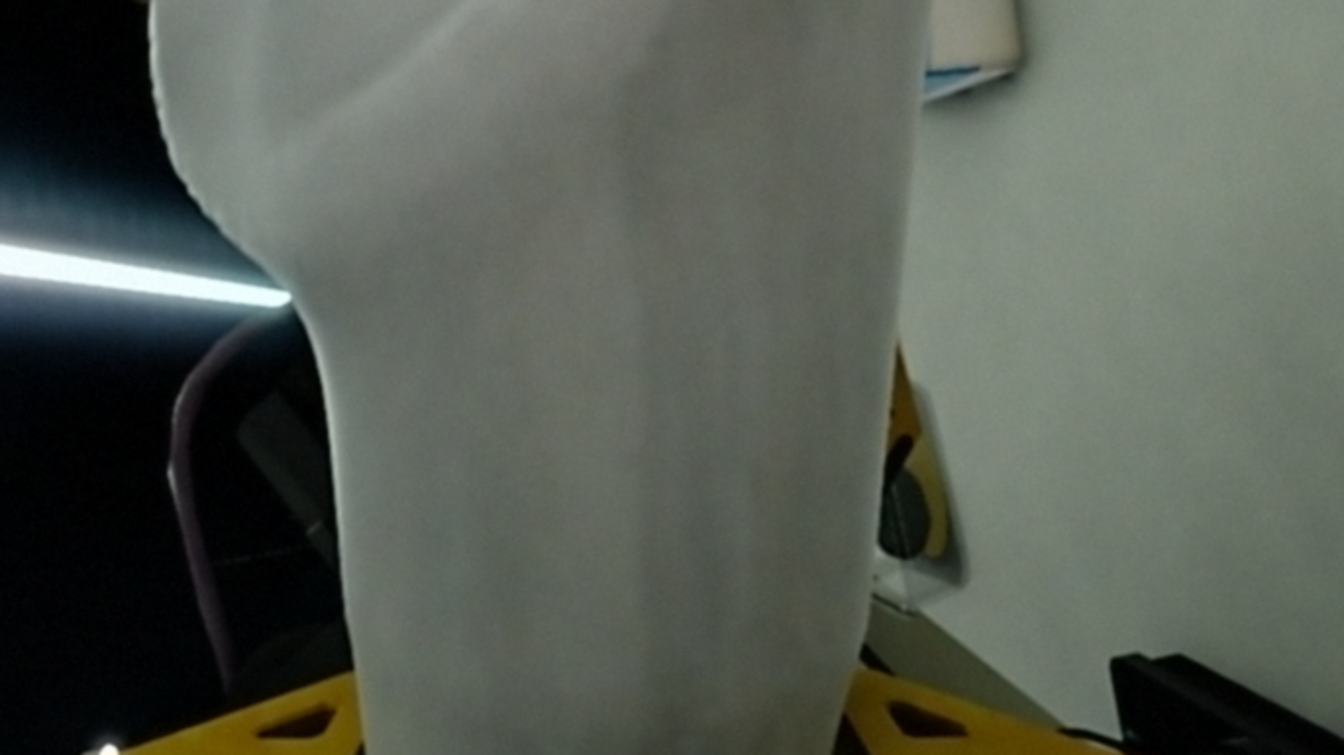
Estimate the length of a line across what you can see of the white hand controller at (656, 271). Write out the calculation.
Actual span: about 4.4 cm
Edges: (215, 224), (900, 298)
Span in pixels = sqrt((900 - 215)^2 + (298 - 224)^2) = 689 px
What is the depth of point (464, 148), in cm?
4.9
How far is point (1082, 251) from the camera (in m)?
0.443
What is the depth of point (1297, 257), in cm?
31.5
